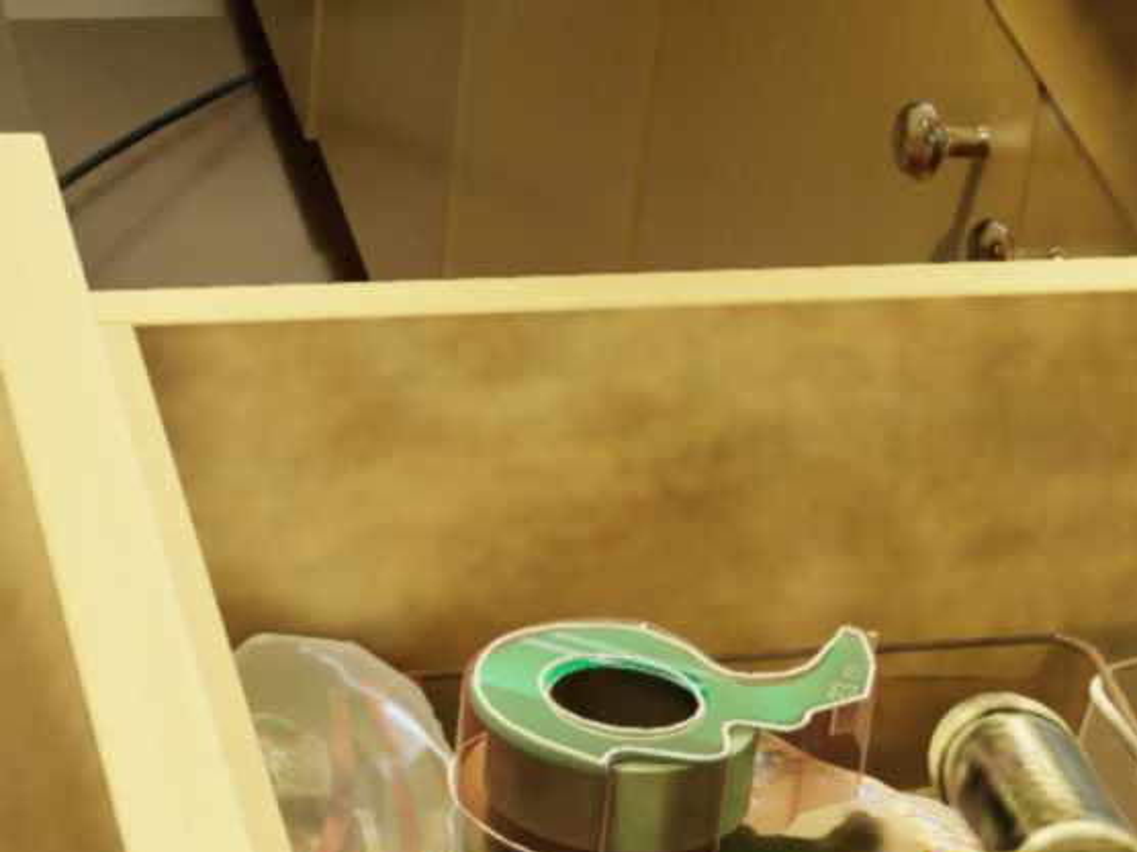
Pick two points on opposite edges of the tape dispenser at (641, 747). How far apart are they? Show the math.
Physical span ≈ 8.0 cm
Opposite edges: (456, 743), (866, 753)
Span in pixels = √((866 - 456)² + (753 - 743)²) = 410 px
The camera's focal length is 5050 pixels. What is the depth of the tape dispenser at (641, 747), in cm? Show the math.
Distance = focal length · physical span / span in pixels = 5050 · 8.0 / 410 = 98.5 cm
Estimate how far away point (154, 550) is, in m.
0.850
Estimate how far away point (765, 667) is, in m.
1.039
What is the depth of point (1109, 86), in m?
1.431
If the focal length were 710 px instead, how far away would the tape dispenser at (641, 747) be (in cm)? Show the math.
Distance = focal length · physical span / span in pixels = 710 · 8.0 / 410 = 13.9 cm
